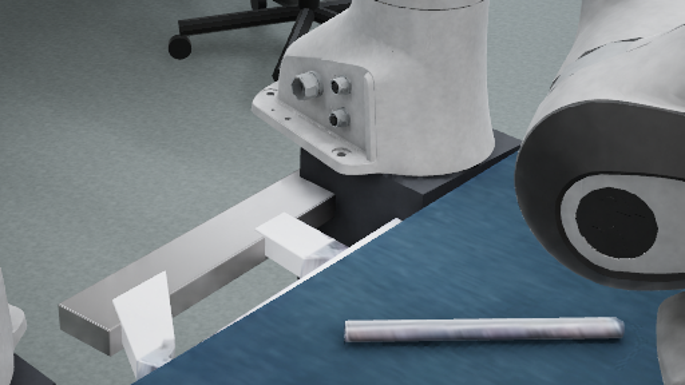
Q: Quick one: depth of the whitish tube at pixel 487,330? [cm]
A: 86.9 centimeters
Q: Quick one: depth of pixel 106,282? [cm]
A: 99.7 centimeters
Q: Quick one: depth of pixel 597,14? [cm]
A: 59.3 centimeters
Q: Quick one: depth of pixel 284,94? [cm]
A: 116.4 centimeters
